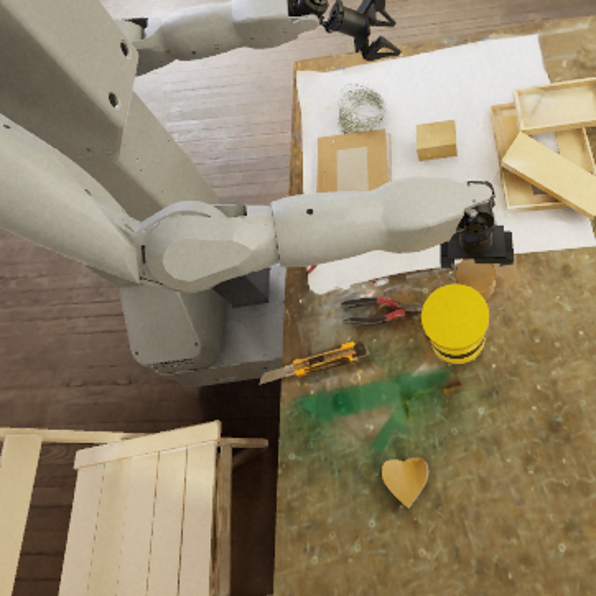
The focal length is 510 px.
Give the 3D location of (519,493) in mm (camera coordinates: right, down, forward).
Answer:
(378, 316, 835)

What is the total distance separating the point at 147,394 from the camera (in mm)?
2014

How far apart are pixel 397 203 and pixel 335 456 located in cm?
48.8

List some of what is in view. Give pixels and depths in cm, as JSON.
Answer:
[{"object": "folding chair", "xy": [167, 545], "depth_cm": 132.5}, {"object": "long rectangular slab", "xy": [568, 175], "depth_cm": 94.6}]

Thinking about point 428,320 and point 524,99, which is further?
point 524,99

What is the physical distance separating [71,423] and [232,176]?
3.626 ft

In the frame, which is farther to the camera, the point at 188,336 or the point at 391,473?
the point at 188,336

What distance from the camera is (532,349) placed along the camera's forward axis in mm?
899

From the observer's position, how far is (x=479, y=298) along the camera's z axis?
83.6 cm

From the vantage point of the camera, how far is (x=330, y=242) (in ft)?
2.329

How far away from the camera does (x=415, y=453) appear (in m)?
0.912

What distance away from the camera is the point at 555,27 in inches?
44.62

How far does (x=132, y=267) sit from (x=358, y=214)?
303mm

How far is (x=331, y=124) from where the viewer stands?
1237 mm

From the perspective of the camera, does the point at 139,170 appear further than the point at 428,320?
Yes

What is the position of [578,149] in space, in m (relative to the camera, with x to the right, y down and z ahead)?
(0.630, -0.339, 0.995)

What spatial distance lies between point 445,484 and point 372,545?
15.3cm

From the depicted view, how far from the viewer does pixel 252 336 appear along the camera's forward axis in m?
1.672
